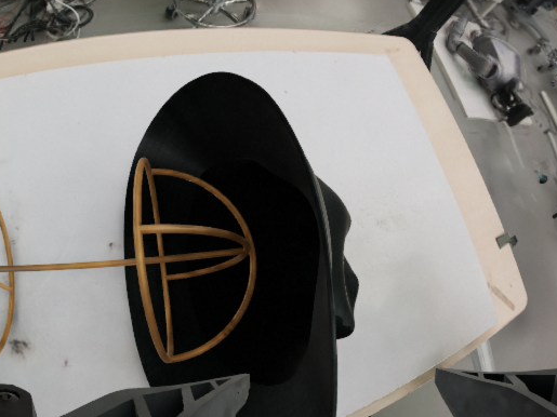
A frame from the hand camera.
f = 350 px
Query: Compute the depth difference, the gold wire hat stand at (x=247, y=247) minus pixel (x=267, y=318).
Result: Approx. -6.6 centimeters.
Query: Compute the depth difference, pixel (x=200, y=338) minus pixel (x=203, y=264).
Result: Approx. -5.3 centimeters.
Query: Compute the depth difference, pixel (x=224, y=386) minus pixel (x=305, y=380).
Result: Approx. -12.3 centimeters.
